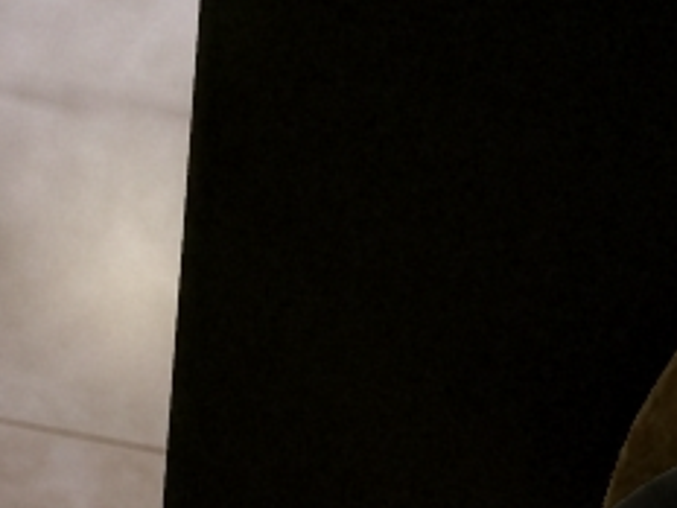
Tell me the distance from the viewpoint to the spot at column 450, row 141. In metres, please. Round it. Depth: 0.23 metres.
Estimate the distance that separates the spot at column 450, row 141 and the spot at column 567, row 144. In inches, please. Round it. Approximately 1 inch.
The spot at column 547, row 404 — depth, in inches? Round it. The depth is 9 inches.
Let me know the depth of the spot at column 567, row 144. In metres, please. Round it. Roughly 0.22 metres from the viewpoint.
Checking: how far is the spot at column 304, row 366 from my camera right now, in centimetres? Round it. It's roughly 24 centimetres from the lens.
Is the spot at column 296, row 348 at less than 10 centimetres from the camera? No
